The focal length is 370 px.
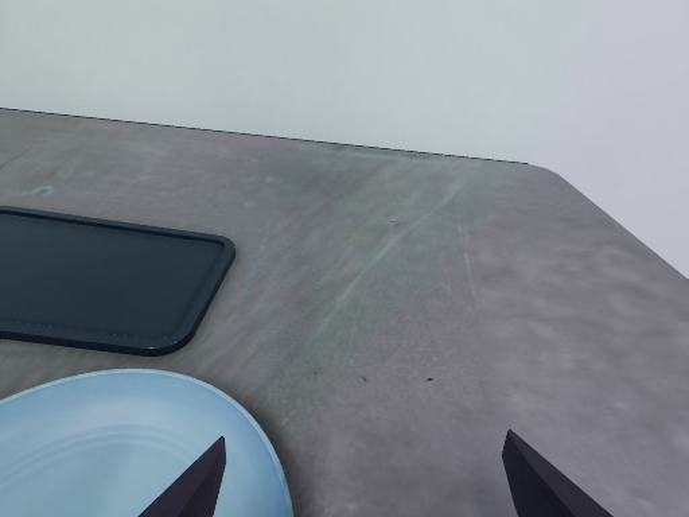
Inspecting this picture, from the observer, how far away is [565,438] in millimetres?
258

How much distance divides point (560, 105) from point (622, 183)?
24.2cm

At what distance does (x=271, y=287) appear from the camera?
350mm

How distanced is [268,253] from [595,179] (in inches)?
28.40

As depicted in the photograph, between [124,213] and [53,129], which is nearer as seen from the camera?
[124,213]

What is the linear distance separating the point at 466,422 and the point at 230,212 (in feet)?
1.124

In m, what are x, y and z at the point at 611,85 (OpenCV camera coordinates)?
(0.474, -0.307, 0.657)

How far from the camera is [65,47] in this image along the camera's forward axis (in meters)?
0.598

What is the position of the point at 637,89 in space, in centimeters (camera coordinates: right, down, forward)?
(52.4, -30.2, 66.2)

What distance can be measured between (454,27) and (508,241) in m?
0.374

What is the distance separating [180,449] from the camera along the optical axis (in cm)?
21.7

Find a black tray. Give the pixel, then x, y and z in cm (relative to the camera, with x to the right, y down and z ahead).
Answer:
(112, 273), at (-20.8, 1.4, 33.2)

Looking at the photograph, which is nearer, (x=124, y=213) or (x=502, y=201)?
(x=124, y=213)

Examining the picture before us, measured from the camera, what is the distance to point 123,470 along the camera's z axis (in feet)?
0.672

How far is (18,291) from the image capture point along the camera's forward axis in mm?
302

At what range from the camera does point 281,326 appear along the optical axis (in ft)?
1.023

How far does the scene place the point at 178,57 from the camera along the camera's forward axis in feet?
2.003
